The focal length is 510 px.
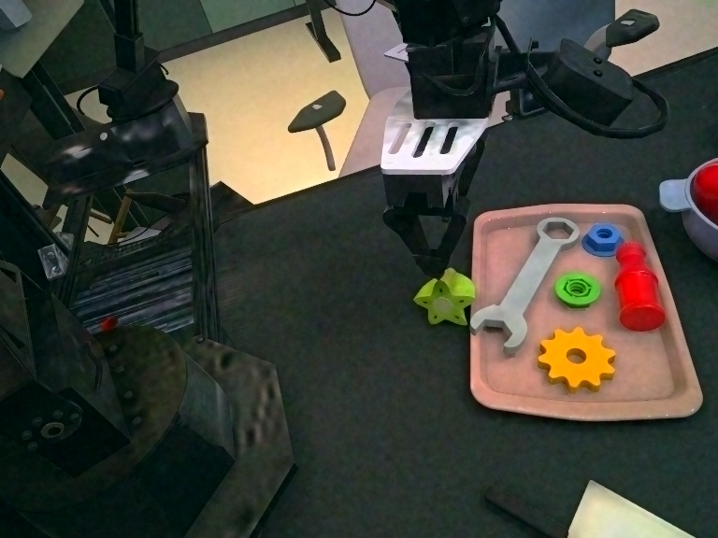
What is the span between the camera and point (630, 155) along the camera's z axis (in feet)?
1.76

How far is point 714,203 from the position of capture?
1.277ft

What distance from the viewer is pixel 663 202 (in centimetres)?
40.8

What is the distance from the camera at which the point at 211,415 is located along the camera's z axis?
329 millimetres

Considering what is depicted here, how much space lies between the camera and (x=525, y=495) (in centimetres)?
32.4

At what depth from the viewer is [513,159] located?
0.57 m

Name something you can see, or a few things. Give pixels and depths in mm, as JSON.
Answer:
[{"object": "light gray wrench", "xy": [512, 311], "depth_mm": 403}, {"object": "small blue toy", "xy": [605, 247], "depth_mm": 441}, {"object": "gear", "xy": [556, 350], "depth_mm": 378}, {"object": "red toy", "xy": [639, 293], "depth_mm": 376}, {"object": "green toy food", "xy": [435, 298], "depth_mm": 417}, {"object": "small green toy", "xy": [573, 299], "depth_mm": 403}]

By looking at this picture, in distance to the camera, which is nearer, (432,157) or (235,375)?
(432,157)

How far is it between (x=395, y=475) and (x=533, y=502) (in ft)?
0.30

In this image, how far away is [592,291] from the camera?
1.327 feet

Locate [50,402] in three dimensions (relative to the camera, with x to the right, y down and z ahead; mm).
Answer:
(-143, 62, 236)

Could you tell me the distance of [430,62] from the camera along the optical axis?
11.76 inches

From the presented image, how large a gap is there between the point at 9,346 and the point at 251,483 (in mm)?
171

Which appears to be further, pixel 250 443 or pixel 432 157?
pixel 250 443

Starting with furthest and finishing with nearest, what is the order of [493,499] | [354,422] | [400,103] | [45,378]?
[354,422]
[400,103]
[493,499]
[45,378]

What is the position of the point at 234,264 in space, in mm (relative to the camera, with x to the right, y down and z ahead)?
(-135, -5, 549)

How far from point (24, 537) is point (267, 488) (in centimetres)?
16.0

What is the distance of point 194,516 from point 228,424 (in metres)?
0.06
